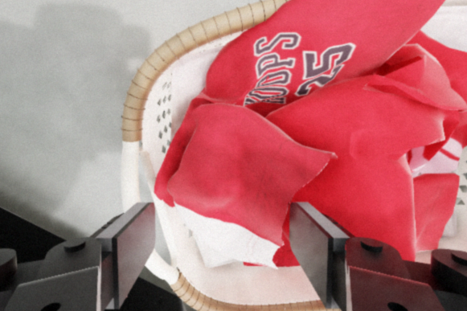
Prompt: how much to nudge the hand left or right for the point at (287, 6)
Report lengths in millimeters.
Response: Just about 31 mm to the right.

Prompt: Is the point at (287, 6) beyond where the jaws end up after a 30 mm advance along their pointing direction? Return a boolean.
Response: False

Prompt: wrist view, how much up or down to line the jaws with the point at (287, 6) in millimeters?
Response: The point at (287, 6) is 103 mm up.

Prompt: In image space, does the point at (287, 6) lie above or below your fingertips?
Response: The point at (287, 6) appears above the fingertips in the camera image.

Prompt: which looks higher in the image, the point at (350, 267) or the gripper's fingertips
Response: The gripper's fingertips are higher in the image.

